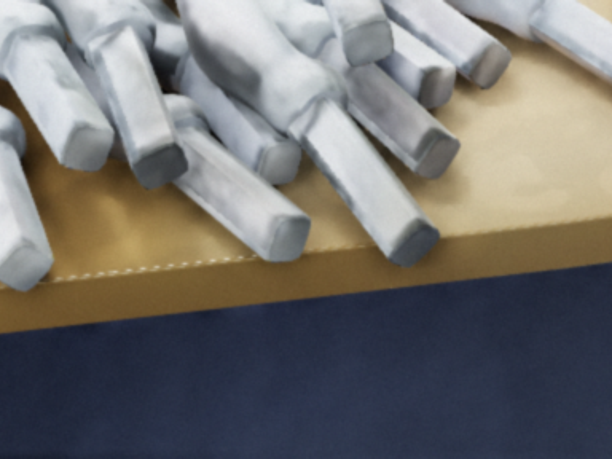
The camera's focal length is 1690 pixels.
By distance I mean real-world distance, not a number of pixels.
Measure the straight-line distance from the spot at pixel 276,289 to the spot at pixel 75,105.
Approx. 11.9 centimetres

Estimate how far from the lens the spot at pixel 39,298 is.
Approx. 74.1 centimetres

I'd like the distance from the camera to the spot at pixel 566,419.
Approx. 166.4 centimetres

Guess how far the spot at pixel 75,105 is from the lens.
Approx. 73.4 centimetres

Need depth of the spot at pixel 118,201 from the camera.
Approx. 77.8 centimetres

